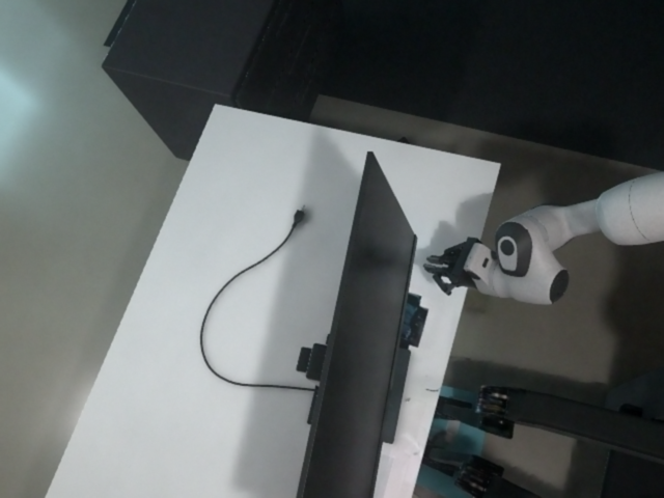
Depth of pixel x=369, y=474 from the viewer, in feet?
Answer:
4.1
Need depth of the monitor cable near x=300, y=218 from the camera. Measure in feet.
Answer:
5.4
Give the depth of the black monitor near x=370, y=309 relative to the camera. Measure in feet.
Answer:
3.8
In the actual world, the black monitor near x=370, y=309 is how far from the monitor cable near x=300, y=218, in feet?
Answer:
1.9
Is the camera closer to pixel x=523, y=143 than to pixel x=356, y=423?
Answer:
no
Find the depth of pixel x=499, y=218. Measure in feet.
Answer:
7.8
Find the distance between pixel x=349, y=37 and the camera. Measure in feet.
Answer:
9.1
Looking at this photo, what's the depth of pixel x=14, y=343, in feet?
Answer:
8.2
